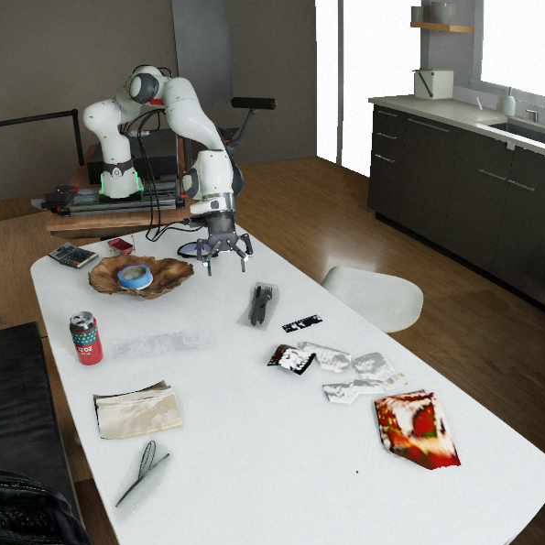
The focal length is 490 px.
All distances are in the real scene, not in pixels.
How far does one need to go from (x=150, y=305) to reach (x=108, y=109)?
2.647 feet

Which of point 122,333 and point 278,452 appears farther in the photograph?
point 122,333

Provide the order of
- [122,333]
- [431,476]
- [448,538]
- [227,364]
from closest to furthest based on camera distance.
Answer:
[448,538] → [431,476] → [227,364] → [122,333]

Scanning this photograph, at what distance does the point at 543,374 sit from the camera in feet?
6.833

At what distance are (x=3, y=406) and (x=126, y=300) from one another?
1.587ft

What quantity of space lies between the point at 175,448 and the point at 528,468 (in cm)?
68.9

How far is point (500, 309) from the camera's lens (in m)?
2.565

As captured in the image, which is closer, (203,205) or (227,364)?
(227,364)

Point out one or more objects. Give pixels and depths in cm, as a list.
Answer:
- small clear bag (129, 495): 77.7 cm
- crumpled snack packet (427, 443): 88.3 cm
- red can (85, 351): 106.3 cm

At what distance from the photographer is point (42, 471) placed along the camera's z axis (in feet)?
3.417

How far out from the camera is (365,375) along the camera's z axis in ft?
3.521

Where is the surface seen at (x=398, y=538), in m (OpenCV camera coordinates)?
(0.222, 0.440, 0.721)

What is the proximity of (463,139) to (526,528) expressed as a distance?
2.050 meters

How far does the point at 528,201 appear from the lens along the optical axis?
236.6 centimetres

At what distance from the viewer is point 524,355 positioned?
86.98 inches

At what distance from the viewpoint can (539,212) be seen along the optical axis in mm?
2320

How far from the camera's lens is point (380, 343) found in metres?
1.180

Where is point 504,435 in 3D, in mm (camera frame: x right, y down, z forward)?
(481, 337, 899)
